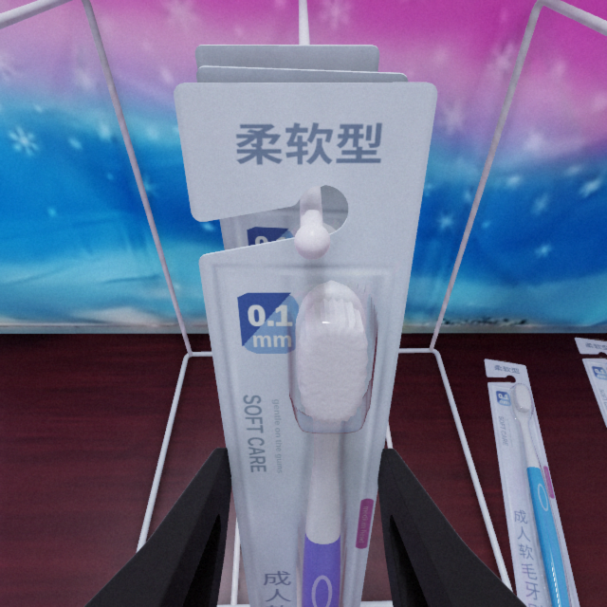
How far away from the viewer does the blue toothbrush packet near 544,545 sit? [centimeters] Reply in plain English.
=> The camera is separated from the blue toothbrush packet near 544,545 by 28.6 centimeters.
Distance, the blue toothbrush packet near 544,545 to the white wire rack near 563,9? [centimeters] Reply in plain English.
=> The straight-line distance between the blue toothbrush packet near 544,545 and the white wire rack near 563,9 is 32.6 centimeters.
Is the purple toothbrush packet near 332,345 further away from the camera than the white wire rack near 563,9?
=> No.
From the camera, how far is the point at 98,79? [centimeters] Reply in plain English.
=> The distance between the lens and the point at 98,79 is 23.9 centimeters.
how far away is the point at 128,564 from the camera in this shot
[centimeters] Reply in plain English.
=> The estimated depth of the point at 128,564 from the camera is 6.6 centimeters.
